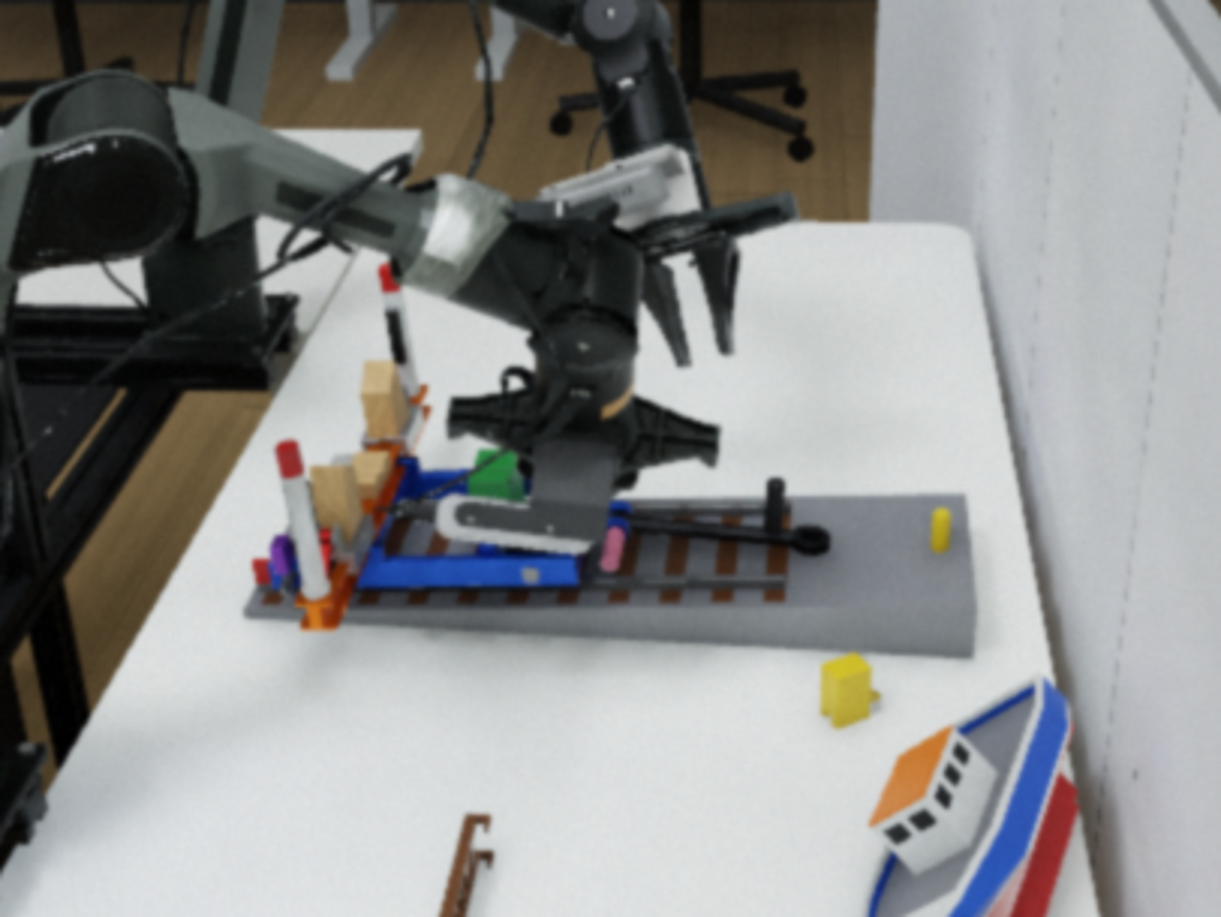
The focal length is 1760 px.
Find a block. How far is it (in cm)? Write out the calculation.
Pixel: (353, 524)
Edges: (325, 466), (361, 562)
Size in pixels = √((361 - 325)² + (562 - 466)²) = 103 px
Real size ≈ 6.6 cm
Depth = focal length × real size / size in pixels = 1760 × 6.6 / 103 = 112.8 cm
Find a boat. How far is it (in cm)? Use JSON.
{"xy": [960, 828], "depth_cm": 89.4}
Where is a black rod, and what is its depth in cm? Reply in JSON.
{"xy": [777, 536], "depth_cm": 118.2}
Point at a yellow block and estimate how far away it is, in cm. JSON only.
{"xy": [849, 702], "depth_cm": 106.4}
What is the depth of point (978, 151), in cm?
176.6
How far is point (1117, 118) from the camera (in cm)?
105.2
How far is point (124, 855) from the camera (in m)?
0.99
